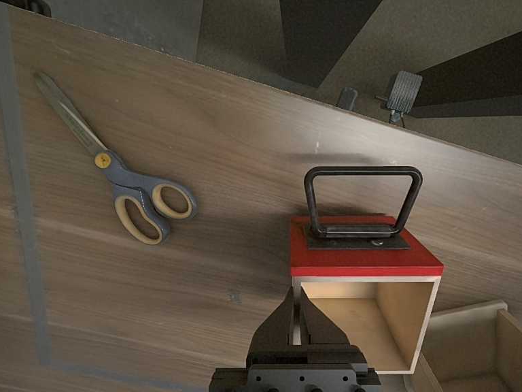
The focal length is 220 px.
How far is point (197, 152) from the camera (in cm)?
23.5
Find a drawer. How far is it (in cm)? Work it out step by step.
Location: (344, 254)
Edges: (289, 269), (442, 269)
Apparent span = 442 - 289 = 153 px
Physical span ≈ 11.6 cm
Distance from the camera = focal length × physical span / apparent span = 220 × 11.6 / 153 = 16.7 cm
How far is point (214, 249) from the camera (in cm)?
27.4
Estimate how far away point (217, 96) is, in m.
0.217
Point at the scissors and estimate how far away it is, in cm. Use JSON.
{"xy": [113, 165], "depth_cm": 22.7}
